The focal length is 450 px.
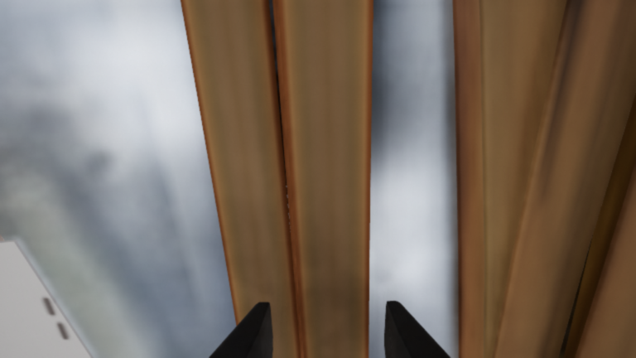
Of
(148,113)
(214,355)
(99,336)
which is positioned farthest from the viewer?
(99,336)

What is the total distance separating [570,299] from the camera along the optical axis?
0.359ft

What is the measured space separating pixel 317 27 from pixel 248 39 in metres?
0.016

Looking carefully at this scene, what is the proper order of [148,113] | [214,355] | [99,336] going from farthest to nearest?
[99,336]
[148,113]
[214,355]

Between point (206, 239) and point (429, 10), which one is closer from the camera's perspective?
point (429, 10)

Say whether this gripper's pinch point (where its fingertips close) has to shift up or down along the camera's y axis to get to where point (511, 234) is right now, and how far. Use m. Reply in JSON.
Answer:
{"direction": "up", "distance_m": 0.023}

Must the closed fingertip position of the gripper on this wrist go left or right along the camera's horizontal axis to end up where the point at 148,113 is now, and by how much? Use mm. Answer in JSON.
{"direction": "left", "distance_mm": 42}

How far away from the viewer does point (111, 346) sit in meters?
0.137

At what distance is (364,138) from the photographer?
0.096 metres

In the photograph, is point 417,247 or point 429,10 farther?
point 417,247

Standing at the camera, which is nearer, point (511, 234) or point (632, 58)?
point (632, 58)

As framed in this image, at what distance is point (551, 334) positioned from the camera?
11.4cm

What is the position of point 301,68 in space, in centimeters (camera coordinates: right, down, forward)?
(-0.3, -2.2, 9.0)

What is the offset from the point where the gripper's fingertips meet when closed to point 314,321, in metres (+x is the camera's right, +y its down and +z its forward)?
(-0.004, 0.001, 0.004)

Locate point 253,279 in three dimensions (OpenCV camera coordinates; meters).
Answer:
(-0.017, 0.027, 0.121)

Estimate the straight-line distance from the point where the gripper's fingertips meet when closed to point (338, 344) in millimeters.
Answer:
12

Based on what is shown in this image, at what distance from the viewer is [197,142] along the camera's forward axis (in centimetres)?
10.7

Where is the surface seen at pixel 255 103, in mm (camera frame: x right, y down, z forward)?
(-14, -17, 100)

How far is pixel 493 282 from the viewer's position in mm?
110

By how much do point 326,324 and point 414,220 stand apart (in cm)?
3.6

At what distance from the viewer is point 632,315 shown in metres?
0.100

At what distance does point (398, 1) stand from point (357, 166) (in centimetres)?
3.5

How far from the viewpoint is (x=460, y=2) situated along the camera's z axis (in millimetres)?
88

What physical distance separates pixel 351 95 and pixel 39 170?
79 millimetres

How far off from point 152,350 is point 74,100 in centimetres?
7.8

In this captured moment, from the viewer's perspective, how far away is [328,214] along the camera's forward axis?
104 millimetres

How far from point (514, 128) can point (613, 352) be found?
0.058 metres
